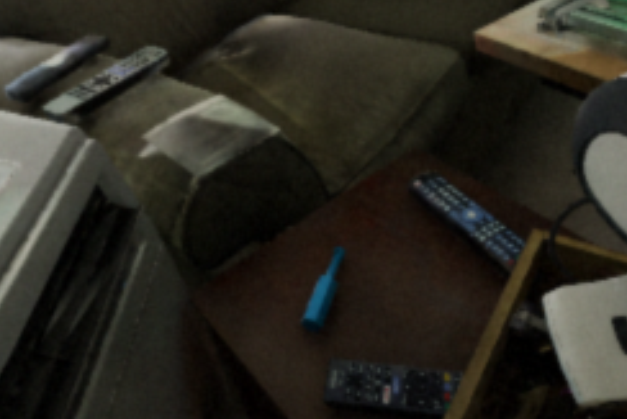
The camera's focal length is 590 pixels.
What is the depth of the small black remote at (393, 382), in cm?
53.1
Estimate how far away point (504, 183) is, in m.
1.58
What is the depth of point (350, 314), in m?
0.64
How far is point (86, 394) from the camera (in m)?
0.50
